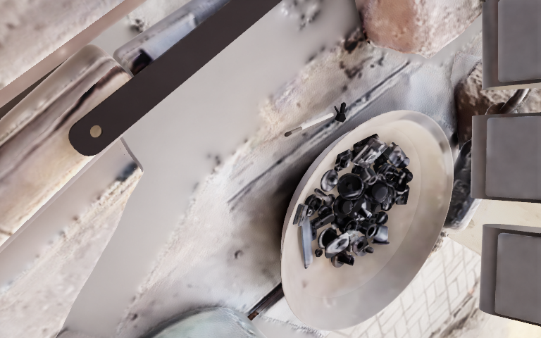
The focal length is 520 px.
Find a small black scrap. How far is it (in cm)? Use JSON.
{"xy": [396, 184], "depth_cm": 47.7}
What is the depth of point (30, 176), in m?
0.191
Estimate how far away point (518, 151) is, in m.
0.164
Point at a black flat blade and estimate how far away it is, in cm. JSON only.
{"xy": [248, 13], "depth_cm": 22.2}
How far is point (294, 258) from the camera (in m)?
0.442
